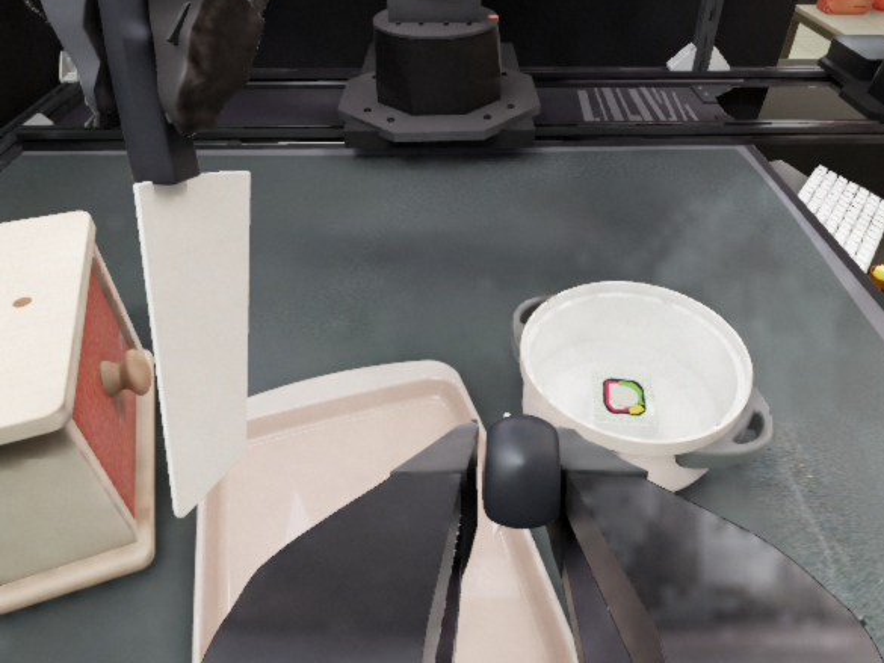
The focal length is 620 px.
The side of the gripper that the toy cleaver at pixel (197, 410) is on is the left.
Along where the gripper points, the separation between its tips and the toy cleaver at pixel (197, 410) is 0.039 m.
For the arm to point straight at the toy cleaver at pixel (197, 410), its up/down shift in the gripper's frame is 0.025 m down.
